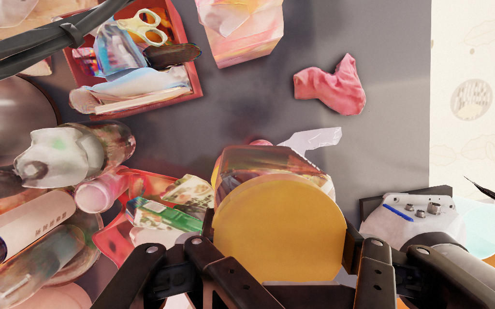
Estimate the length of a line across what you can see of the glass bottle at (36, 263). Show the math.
Actual size ~ 6.9 cm
Edges: (25, 248), (48, 280)
Size in the image = sqrt((48 - 25)**2 + (280 - 248)**2) = 39 px
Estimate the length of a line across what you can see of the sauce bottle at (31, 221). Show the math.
Actual size ~ 6.2 cm
Edges: (20, 205), (41, 236)
Size in the image = sqrt((41 - 20)**2 + (236 - 205)**2) = 37 px
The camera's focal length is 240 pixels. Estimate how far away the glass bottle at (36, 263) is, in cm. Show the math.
Distance from the camera = focal length * actual size / size in the image = 240 * 6.9 / 39 = 42.5 cm
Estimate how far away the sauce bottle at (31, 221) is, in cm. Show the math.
Distance from the camera = focal length * actual size / size in the image = 240 * 6.2 / 37 = 40.2 cm
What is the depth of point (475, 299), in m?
0.084
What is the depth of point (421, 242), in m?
0.416
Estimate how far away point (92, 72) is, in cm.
36.7
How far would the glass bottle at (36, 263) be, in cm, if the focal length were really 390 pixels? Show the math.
Distance from the camera = focal length * actual size / size in the image = 390 * 6.9 / 39 = 69.0 cm
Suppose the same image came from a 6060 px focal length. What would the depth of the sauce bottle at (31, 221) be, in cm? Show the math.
Distance from the camera = focal length * actual size / size in the image = 6060 * 6.2 / 37 = 1015.5 cm
